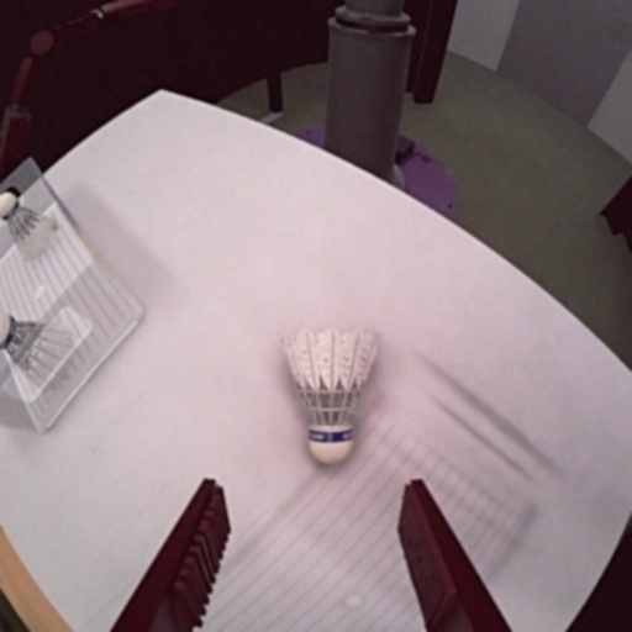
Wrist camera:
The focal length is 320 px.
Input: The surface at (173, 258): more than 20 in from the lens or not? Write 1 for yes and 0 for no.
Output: 0
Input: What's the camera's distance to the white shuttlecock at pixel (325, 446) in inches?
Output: 6.6 in
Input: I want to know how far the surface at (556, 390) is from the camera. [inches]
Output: 7.9 in
